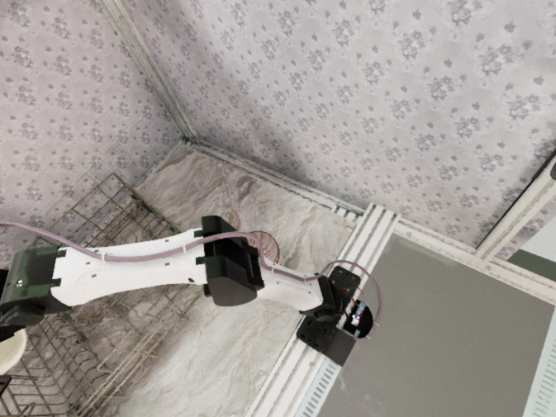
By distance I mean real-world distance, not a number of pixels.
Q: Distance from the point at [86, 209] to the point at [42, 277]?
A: Approx. 28.4 inches
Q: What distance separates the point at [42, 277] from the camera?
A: Approx. 14.8 inches
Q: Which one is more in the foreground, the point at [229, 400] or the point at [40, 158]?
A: The point at [229, 400]
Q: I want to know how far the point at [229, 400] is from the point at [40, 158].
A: Approx. 30.6 inches
